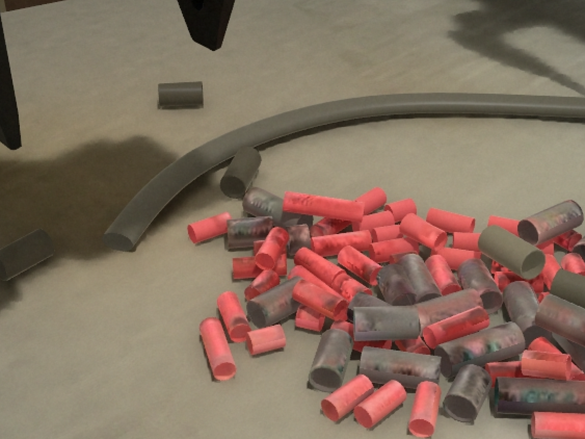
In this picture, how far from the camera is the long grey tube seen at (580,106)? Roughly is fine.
47 cm
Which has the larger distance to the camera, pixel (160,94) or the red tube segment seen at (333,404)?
pixel (160,94)
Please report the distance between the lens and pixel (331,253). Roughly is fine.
38 cm
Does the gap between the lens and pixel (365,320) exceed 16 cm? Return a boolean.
true
